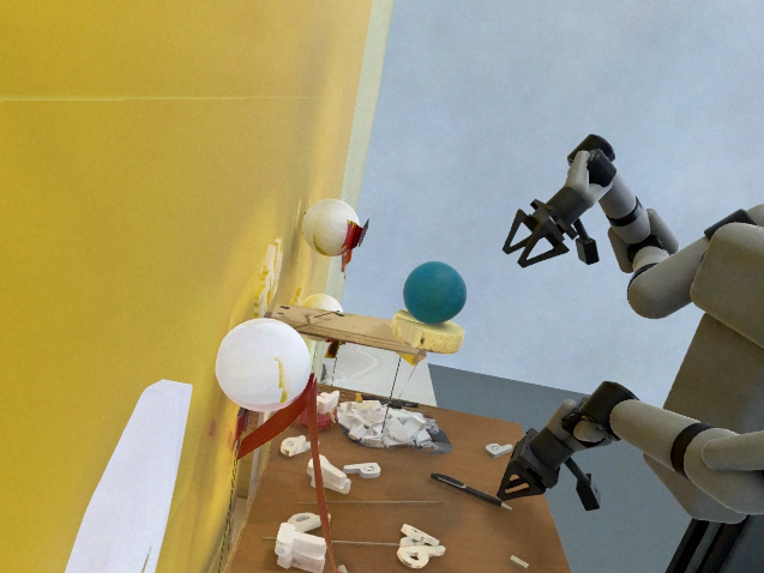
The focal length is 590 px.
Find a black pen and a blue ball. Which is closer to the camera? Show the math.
Black pen: pixel (475, 493), depth ≈ 97.5 cm
Blue ball: pixel (439, 299), depth ≈ 74.1 cm
Comparison: 74.1 < 97.5
Closer to the camera: blue ball
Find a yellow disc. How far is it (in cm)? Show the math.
Pixel: (417, 331)
Edges: (392, 324), (462, 342)
Apparent span = √((462 − 392)² + (342 − 324)²) = 72 px
True span ≈ 9.5 cm
Distance from the camera = focal length × true span ÷ apparent span = 590 × 9.5 ÷ 72 = 77.8 cm
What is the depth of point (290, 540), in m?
0.756
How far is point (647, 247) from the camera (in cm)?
117.4
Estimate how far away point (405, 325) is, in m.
0.759
